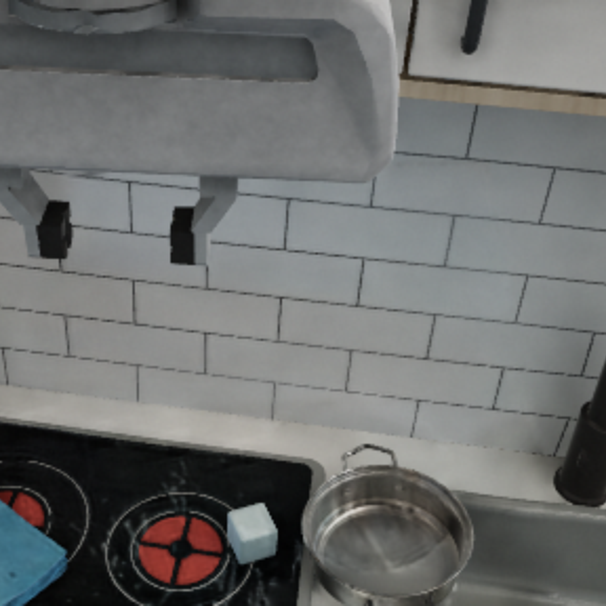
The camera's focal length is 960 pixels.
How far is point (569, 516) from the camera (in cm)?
61.8
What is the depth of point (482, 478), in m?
0.65
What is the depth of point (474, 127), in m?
0.53
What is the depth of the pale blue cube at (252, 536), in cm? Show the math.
Real size ≈ 3.2 cm
Opposite edges: (245, 507), (259, 559)
Apparent size = √((259 - 245)² + (559 - 507)²) = 54 px
Depth = focal length · real size / apparent size = 960 · 3.2 / 54 = 56.9 cm
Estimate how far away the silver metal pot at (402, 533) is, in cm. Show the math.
Real size ≈ 10.0 cm
Opposite edges: (313, 492), (454, 585)
Apparent size = √((454 - 313)² + (585 - 492)²) = 169 px
Depth = focal length · real size / apparent size = 960 · 10.0 / 169 = 56.8 cm
